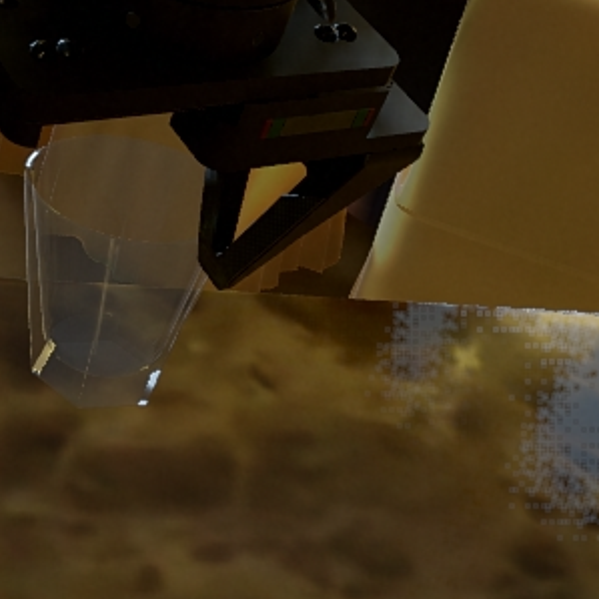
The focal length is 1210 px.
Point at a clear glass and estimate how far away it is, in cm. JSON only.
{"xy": [91, 305], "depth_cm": 43.1}
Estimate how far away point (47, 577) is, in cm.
39.9
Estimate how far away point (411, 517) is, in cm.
46.0
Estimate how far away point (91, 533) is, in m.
0.42
